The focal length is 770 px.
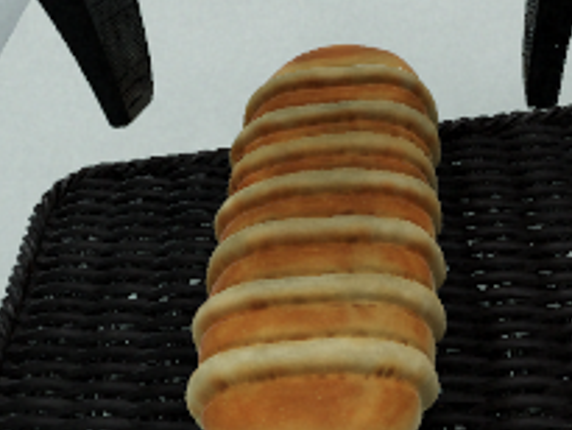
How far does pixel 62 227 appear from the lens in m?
0.276

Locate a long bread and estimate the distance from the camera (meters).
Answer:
(355, 350), 0.173 meters

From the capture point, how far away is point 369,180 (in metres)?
0.206

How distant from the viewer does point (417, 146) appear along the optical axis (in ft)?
0.739

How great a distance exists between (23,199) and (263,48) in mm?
167

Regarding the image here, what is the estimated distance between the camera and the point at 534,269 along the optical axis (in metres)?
0.221

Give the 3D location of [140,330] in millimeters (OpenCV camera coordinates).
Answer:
(-43, 35, 240)

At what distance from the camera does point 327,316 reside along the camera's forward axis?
0.593 ft

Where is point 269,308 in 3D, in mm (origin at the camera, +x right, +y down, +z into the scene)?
(-3, 22, 188)

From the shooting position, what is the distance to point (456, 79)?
0.431 metres

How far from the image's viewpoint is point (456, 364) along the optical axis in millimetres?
206

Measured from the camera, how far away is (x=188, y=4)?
0.540m
